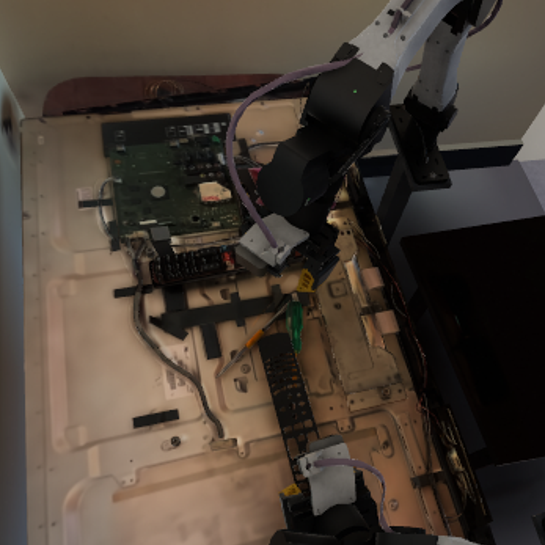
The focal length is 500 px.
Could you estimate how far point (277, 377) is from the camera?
718mm

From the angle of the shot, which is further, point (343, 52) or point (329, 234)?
point (329, 234)

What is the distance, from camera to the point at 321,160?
0.53 metres

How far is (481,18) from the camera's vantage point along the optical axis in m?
0.63

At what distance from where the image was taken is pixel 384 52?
20.75 inches

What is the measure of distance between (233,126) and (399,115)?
1.957 feet

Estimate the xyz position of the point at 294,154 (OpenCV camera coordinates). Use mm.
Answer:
(25, -113, 500)

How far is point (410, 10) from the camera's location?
53.5 centimetres

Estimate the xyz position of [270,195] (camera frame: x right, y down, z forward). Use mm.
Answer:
(2, -78, 533)

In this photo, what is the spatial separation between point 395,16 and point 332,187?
0.18 metres

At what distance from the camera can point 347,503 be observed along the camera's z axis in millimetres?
552

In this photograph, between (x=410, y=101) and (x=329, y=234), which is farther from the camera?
(x=410, y=101)

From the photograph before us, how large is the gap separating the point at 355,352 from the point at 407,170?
0.39 m

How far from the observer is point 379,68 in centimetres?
52.3

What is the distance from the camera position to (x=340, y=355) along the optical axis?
77.3cm

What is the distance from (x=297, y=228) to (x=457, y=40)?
345 mm
